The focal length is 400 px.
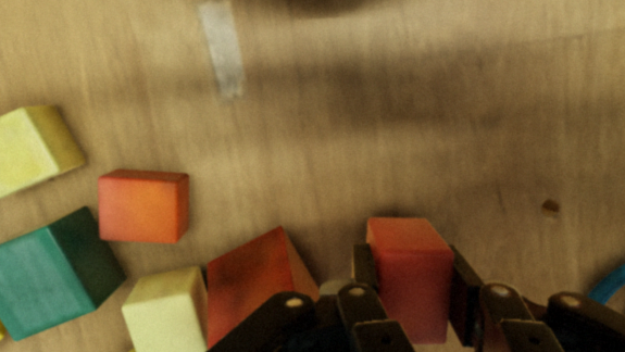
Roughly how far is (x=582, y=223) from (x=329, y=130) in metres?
0.134

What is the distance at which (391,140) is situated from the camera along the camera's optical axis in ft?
0.600

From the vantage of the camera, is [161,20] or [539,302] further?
[539,302]

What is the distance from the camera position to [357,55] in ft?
0.572

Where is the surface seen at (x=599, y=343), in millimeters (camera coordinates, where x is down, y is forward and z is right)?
(49, 111, 83)

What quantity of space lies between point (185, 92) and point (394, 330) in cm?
13.6

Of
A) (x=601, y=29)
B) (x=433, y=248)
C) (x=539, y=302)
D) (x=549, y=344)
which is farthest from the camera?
(x=539, y=302)

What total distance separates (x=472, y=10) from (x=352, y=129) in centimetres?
7.5

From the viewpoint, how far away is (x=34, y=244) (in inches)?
6.73

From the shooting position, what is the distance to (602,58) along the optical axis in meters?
0.169

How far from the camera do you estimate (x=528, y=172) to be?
0.184 m

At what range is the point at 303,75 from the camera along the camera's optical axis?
17.7 centimetres

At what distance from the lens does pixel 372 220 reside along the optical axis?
17.1 cm

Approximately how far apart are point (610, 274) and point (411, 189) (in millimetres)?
112

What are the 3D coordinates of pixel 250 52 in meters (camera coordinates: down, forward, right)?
(-0.054, 0.176, -0.027)

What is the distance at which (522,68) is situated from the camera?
0.565 feet

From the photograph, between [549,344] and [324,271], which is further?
[324,271]
